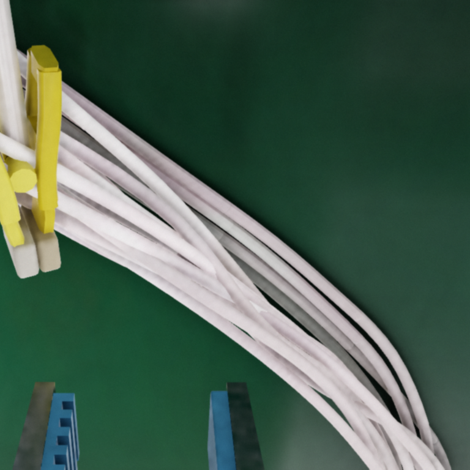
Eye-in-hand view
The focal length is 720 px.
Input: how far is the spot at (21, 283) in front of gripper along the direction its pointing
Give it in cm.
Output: 9.6 centimeters.
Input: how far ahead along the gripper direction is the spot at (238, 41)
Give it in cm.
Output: 8.0 centimeters.
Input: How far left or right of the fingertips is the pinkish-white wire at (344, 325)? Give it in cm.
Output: Right by 6.3 centimeters.
